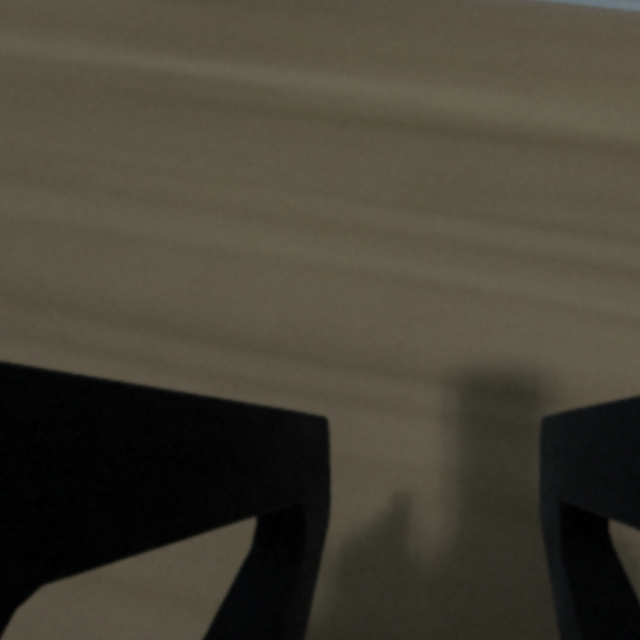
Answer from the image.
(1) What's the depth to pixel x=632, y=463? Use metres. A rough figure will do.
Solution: 0.04 metres.
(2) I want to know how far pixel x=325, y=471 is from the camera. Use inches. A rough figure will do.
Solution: 3 inches.
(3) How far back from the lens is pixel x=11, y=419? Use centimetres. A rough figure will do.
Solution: 3 centimetres.
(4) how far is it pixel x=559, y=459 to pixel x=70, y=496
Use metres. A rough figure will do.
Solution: 0.05 metres.
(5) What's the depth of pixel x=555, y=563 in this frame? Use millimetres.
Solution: 71 millimetres.
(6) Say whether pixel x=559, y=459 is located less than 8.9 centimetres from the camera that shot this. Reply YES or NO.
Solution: YES.
